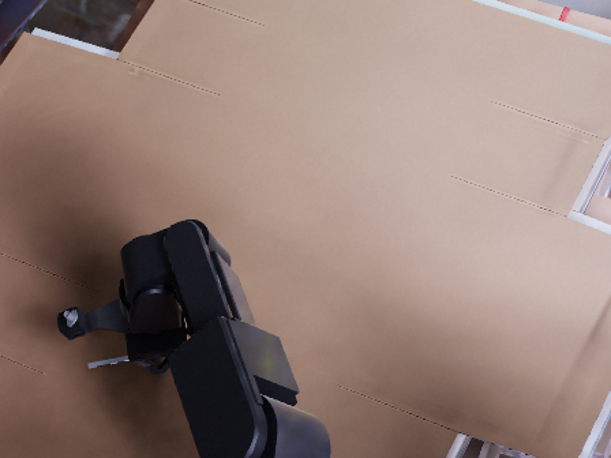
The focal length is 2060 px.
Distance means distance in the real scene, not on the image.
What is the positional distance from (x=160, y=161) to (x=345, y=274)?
11.39 inches

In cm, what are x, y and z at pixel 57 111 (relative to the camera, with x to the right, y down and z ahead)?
(-31.3, -14.9, 261.1)

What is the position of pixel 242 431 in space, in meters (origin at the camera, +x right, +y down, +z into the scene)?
(-0.062, 0.199, 2.026)

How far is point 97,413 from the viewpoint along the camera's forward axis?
2367mm

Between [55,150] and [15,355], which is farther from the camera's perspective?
[55,150]

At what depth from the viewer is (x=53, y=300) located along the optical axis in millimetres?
2457

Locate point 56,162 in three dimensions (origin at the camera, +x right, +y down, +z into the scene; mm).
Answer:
(-309, -82, 2567)

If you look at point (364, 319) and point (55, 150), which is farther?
point (55, 150)

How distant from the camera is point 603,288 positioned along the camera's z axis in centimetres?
239.4

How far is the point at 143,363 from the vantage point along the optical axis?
2336mm

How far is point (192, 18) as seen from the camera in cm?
267.3

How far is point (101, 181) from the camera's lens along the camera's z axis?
8.349 feet

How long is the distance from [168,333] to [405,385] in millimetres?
278

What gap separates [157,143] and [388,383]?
452 mm

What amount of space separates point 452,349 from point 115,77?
59.0 cm

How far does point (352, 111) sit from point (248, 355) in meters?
0.569

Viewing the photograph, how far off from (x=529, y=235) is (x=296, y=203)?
0.285 metres

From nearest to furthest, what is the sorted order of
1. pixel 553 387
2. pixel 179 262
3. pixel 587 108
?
pixel 179 262 < pixel 553 387 < pixel 587 108

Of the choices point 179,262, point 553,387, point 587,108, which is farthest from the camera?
point 587,108

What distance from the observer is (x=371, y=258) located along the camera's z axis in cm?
244.7

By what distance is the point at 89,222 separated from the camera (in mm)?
2513

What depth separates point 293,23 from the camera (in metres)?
2.652

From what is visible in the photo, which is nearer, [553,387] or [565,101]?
[553,387]
